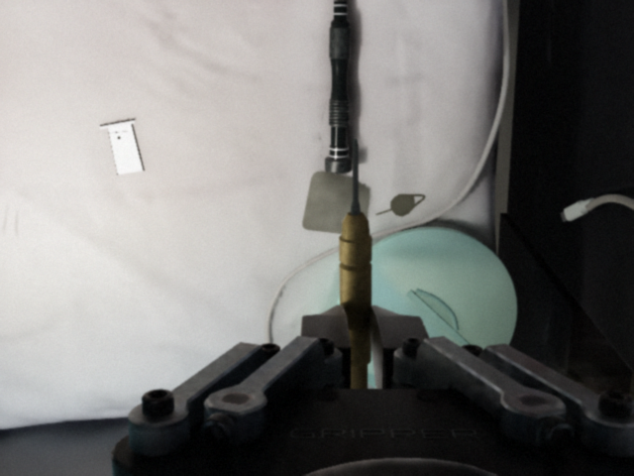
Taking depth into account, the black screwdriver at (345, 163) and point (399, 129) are 4.1 cm apart.
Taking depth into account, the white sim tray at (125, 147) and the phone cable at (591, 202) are 28.8 cm apart.
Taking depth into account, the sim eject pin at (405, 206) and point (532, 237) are 21.9 cm apart.
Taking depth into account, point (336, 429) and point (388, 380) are 5.1 cm apart.
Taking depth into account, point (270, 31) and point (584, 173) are 23.7 cm apart.
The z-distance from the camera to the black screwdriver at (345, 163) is 42.0 cm.
